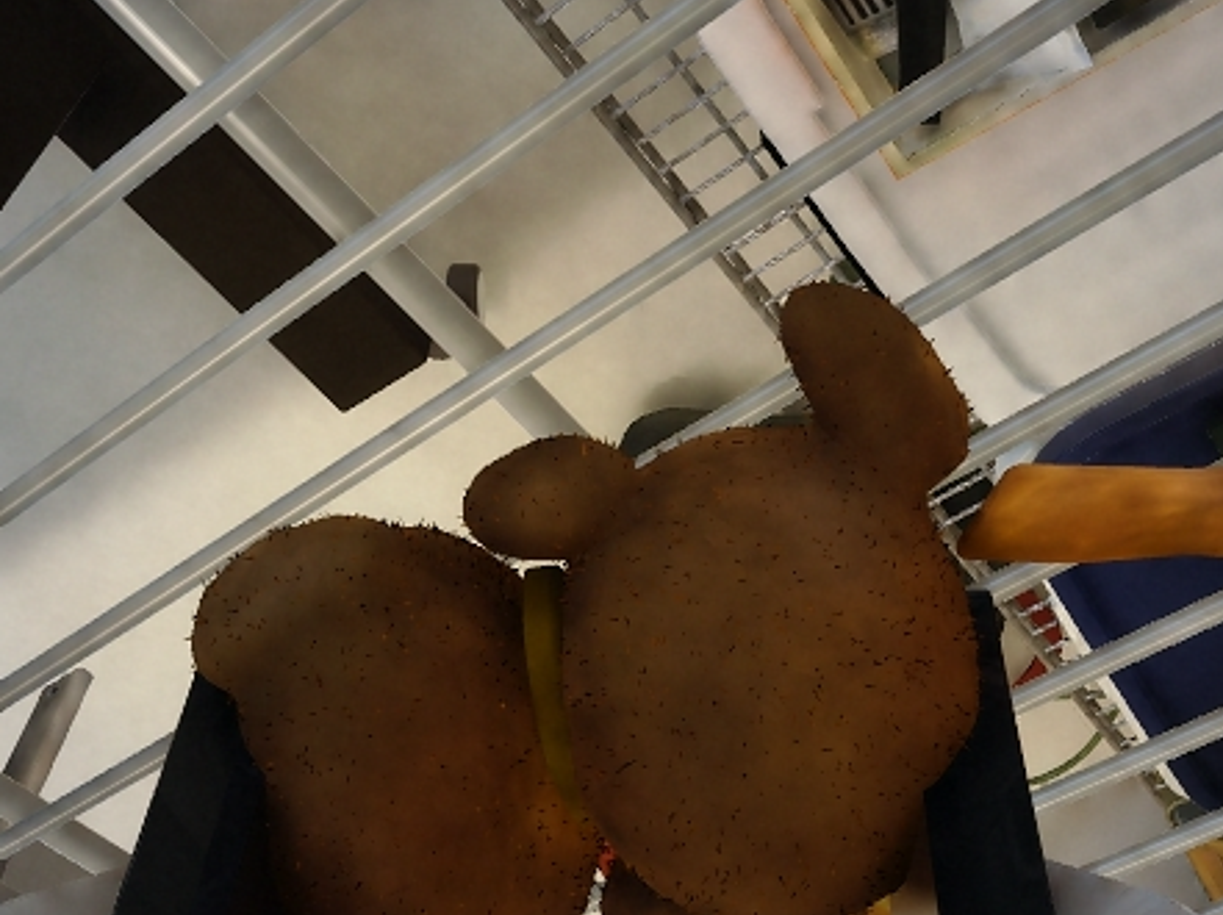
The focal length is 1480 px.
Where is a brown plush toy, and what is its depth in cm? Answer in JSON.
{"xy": [434, 858], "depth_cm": 9.8}
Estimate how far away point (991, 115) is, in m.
0.521
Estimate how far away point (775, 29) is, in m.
0.563
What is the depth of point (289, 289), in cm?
15.4
